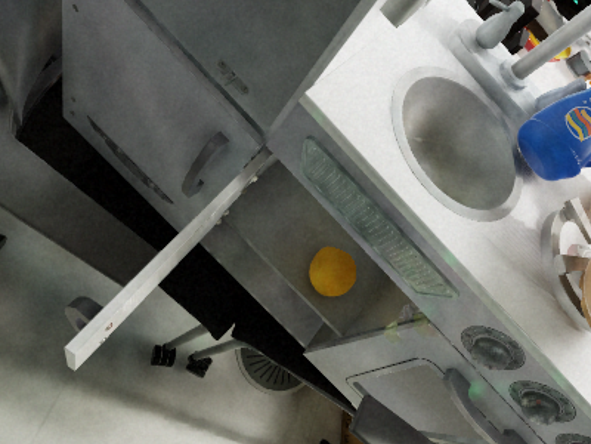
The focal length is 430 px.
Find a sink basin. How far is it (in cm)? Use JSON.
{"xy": [473, 163], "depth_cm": 46.9}
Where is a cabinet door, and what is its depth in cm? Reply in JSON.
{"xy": [183, 151], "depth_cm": 49.6}
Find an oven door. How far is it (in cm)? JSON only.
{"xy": [433, 379], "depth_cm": 52.3}
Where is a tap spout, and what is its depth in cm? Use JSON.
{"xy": [534, 59], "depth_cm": 43.7}
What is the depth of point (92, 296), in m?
1.01
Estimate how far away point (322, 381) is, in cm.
73.9
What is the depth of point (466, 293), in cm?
38.4
